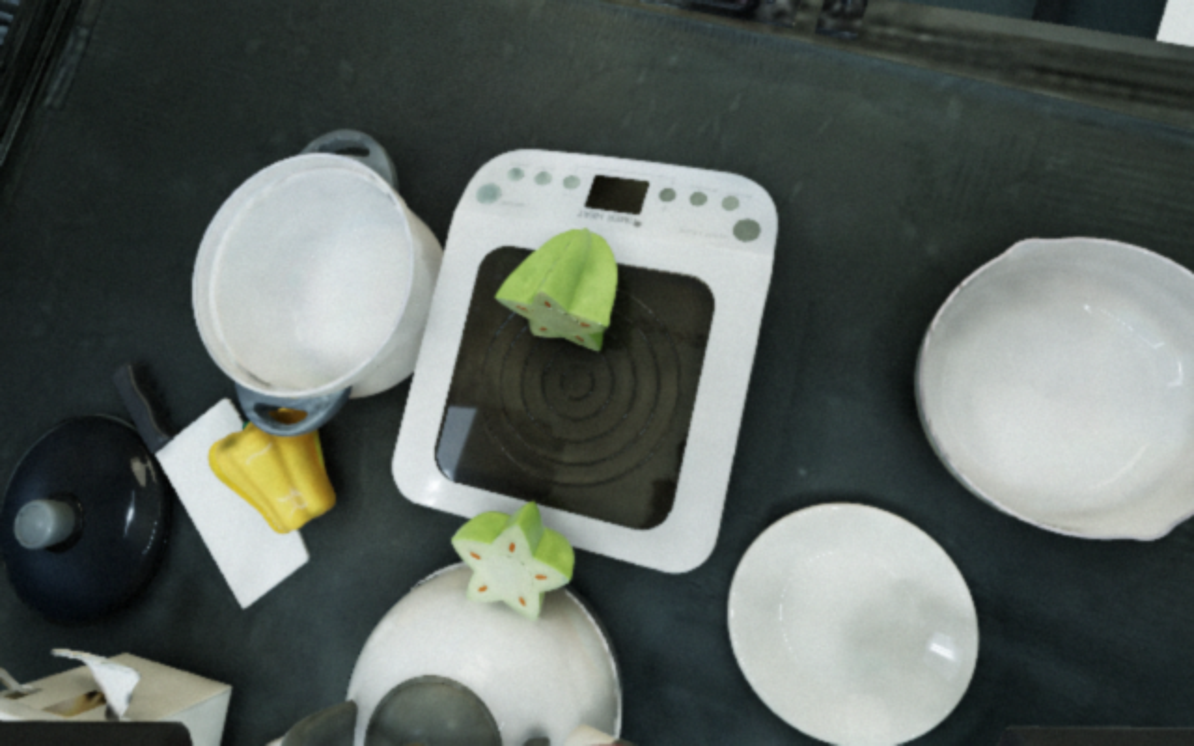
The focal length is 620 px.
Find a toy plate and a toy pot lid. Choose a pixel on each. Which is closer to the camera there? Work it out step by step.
Toy plate: at (857, 668), depth ≈ 26.8 cm
Toy pot lid: at (112, 517), depth ≈ 34.4 cm
Depths: 26.8 < 34.4
Closer: toy plate
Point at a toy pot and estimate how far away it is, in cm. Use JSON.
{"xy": [305, 301], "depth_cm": 34.9}
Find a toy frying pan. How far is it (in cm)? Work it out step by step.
Position in the image: (1047, 413)
Edge pixels: (1054, 238), (1054, 531)
Apparent size = 531 - 238 = 293 px
Real size ≈ 11.7 cm
Depth = focal length * real size / apparent size = 620 * 11.7 / 293 = 24.8 cm
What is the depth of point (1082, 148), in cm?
27.9
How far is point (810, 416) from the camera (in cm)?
28.9
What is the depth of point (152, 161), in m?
0.389
